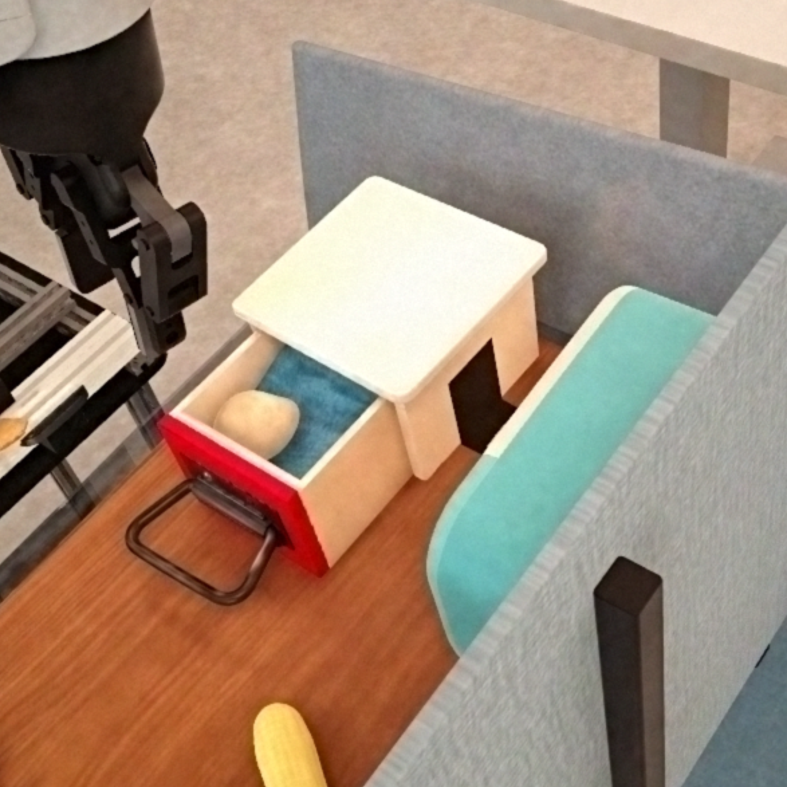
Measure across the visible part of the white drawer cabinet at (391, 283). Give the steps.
Physical span ≈ 17.0 cm
Edges: (320, 220), (509, 387)
Span in pixels = √((509 − 320)² + (387 − 220)²) = 252 px
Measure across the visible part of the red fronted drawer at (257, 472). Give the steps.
Physical span ≈ 13.8 cm
Edges: (178, 403), (345, 550)
Span in pixels = √((345 − 178)² + (550 − 403)²) = 222 px
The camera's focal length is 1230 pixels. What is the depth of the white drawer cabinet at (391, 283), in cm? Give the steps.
Depth = focal length × physical span ÷ span in pixels = 1230 × 17.0 ÷ 252 = 83.0 cm
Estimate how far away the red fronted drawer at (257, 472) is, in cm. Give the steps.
Depth = focal length × physical span ÷ span in pixels = 1230 × 13.8 ÷ 222 = 76.5 cm
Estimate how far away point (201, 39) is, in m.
2.346
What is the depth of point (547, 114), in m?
0.812
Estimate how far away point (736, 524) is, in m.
0.625
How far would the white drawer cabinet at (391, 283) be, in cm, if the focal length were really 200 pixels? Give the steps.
Depth = focal length × physical span ÷ span in pixels = 200 × 17.0 ÷ 252 = 13.5 cm
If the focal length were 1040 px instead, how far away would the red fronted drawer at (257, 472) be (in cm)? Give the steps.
Depth = focal length × physical span ÷ span in pixels = 1040 × 13.8 ÷ 222 = 64.6 cm
